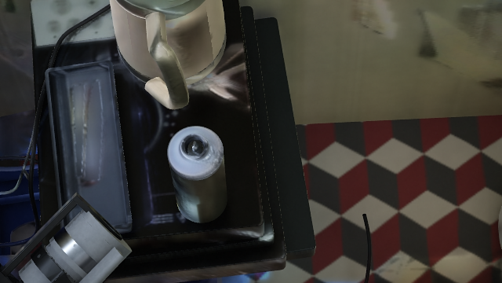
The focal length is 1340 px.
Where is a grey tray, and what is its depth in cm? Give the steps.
Pixel: (85, 131)
Edge pixels: (53, 154), (123, 145)
Size in the image = sqrt((123 - 53)**2 + (154 - 145)**2) = 71 px
Physical size ~ 9.6 cm
Depth = focal length * physical size / size in the image = 1340 * 9.6 / 71 = 181.2 cm
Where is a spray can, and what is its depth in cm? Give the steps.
Pixel: (193, 167)
Edge pixels: (171, 176), (225, 172)
Size in the image = sqrt((225 - 171)**2 + (176 - 172)**2) = 54 px
Physical size ~ 6.9 cm
Depth = focal length * physical size / size in the image = 1340 * 6.9 / 54 = 171.2 cm
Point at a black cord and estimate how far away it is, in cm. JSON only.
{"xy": [364, 218], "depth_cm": 230.6}
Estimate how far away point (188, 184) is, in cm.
169.2
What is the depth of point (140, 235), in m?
1.831
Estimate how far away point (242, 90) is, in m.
1.908
